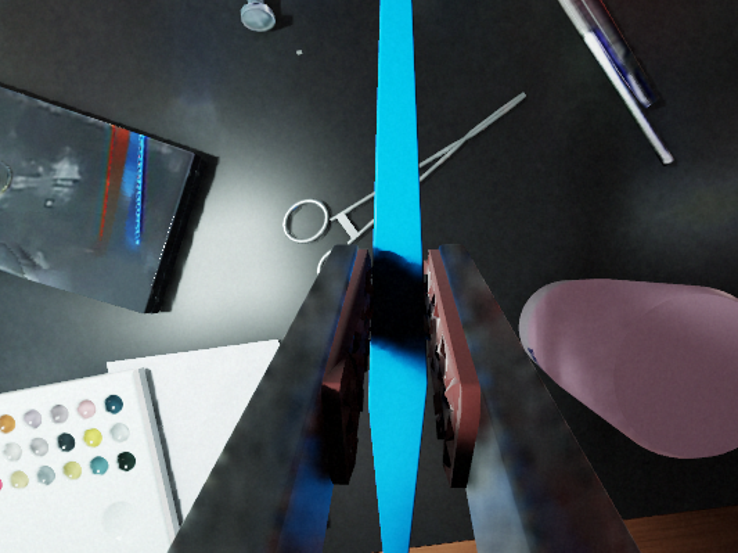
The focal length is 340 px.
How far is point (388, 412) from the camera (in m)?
0.075
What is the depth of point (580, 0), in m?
0.149
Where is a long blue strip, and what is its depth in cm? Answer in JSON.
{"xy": [393, 306], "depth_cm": 7.4}
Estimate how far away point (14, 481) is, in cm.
16.6
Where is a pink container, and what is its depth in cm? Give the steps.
Position in the image: (672, 373)
Edge pixels: (644, 447), (656, 282)
Size in pixels = sqrt((656 - 644)^2 + (447 - 282)^2) = 165 px
Actual size: about 4.5 cm
Distance = focal length * actual size / size in pixels = 340 * 4.5 / 165 = 9.3 cm
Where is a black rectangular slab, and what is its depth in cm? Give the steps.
Position in the image: (89, 186)
Edge pixels: (27, 278), (80, 113)
Size in pixels = sqrt((80 - 27)^2 + (278 - 113)^2) = 173 px
Actual size: about 8.1 cm
Distance = focal length * actual size / size in pixels = 340 * 8.1 / 173 = 15.9 cm
